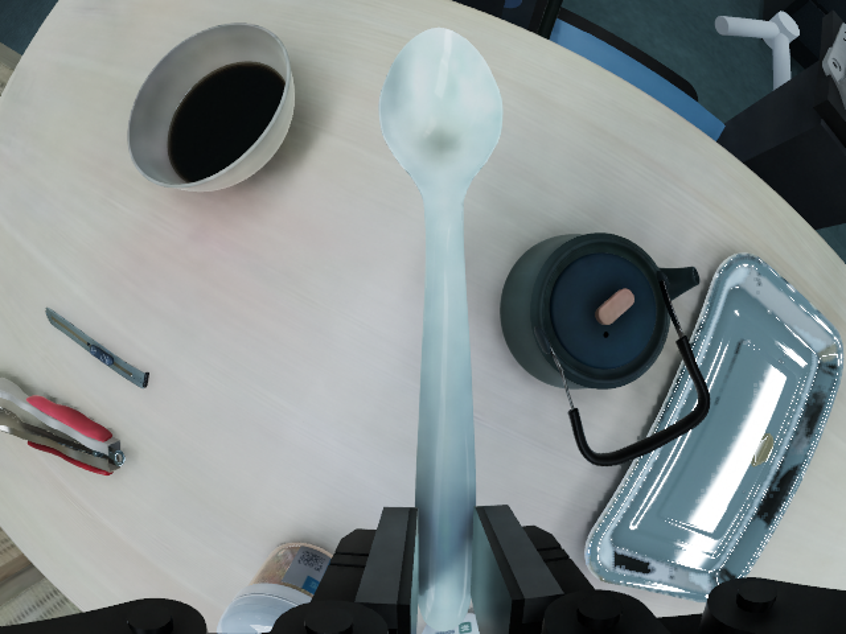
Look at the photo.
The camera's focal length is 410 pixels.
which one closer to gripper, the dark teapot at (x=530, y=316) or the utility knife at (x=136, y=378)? The dark teapot
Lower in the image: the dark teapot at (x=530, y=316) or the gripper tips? The gripper tips
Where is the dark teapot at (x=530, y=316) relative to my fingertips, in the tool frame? 4.8 cm right, 5.9 cm up, 12.3 cm forward
